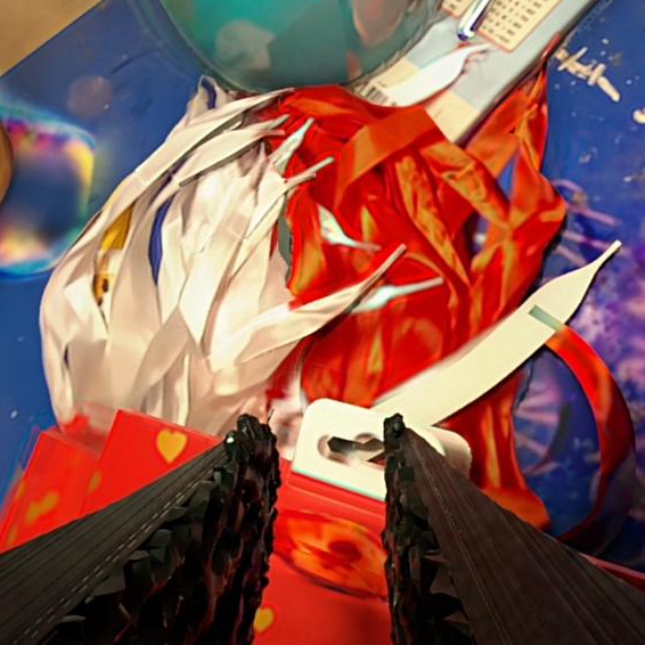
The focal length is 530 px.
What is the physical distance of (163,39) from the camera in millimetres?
298

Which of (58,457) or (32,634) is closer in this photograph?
(32,634)

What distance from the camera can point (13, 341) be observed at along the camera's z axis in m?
0.294

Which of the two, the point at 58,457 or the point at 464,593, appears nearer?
the point at 464,593

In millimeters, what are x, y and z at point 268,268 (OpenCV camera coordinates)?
(-22, -26, 232)

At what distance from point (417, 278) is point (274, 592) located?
115 millimetres

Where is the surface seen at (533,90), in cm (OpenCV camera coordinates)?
(9.9, -10.9, 22.7)

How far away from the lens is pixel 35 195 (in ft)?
1.000

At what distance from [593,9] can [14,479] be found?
0.356 metres

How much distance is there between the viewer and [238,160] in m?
0.245

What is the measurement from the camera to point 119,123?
298mm

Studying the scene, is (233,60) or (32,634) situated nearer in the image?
(32,634)

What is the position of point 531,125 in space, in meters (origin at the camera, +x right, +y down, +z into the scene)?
(0.096, -0.090, 0.224)

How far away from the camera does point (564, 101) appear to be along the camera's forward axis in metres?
0.230

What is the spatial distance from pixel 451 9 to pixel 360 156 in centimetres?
9.6

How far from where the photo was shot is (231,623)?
6.9cm

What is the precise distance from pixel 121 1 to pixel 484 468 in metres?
0.326

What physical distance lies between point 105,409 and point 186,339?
0.166 ft

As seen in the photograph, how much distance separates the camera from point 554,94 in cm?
23.2

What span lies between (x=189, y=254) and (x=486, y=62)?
165mm

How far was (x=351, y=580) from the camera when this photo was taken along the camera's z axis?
16.7 cm
